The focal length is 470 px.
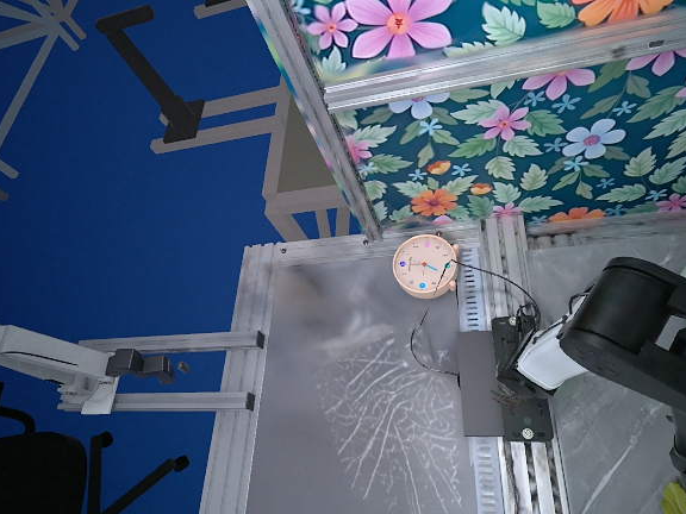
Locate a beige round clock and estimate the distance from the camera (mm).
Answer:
(421, 270), 879 mm

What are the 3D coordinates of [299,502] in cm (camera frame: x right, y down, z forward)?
(-7.3, 41.1, 78.1)

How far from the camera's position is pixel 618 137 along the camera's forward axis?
737 millimetres

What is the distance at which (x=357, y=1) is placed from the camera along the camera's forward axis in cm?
55.3

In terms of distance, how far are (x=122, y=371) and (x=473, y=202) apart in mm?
692

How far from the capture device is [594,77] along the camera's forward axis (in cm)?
64.1

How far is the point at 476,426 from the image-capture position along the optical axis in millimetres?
744

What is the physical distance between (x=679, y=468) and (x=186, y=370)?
0.724 m

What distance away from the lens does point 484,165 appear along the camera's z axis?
80.7cm

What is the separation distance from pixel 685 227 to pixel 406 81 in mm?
591

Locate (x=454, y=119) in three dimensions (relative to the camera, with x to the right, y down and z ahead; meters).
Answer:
(0.169, -0.209, 0.714)

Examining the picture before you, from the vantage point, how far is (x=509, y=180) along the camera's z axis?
0.838m

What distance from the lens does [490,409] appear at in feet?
2.462

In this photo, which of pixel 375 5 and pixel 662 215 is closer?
pixel 375 5

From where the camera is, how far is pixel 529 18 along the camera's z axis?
1.865 feet

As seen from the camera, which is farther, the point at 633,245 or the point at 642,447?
the point at 633,245

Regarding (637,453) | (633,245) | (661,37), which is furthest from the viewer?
(633,245)

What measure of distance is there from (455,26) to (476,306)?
0.472 meters
